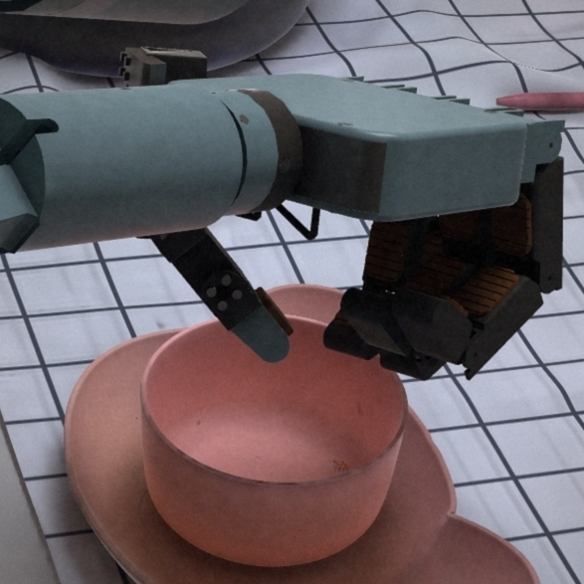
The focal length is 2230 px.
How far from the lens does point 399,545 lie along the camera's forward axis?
3.007ft

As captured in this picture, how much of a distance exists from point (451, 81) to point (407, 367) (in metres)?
0.41

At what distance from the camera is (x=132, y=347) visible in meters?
0.98

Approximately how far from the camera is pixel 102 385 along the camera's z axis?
96.4 centimetres

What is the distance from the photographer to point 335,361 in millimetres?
950

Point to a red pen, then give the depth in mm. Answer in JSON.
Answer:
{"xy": [554, 101], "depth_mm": 1241}

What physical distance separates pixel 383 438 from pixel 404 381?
0.10 m

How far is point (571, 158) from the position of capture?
1.20 m

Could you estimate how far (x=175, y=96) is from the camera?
71.3 cm

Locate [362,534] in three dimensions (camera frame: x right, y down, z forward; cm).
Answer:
(2.9, 10.1, 92.8)

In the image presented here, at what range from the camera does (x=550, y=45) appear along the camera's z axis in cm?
130.6

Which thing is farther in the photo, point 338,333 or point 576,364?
point 576,364

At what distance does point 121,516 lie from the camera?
36.02 inches

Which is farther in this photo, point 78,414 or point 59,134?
point 78,414

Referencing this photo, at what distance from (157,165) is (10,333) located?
347 millimetres

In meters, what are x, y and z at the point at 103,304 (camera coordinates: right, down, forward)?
(-0.089, 0.006, 1.050)

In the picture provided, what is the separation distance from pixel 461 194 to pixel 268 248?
344 mm

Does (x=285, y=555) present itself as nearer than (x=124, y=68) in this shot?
No
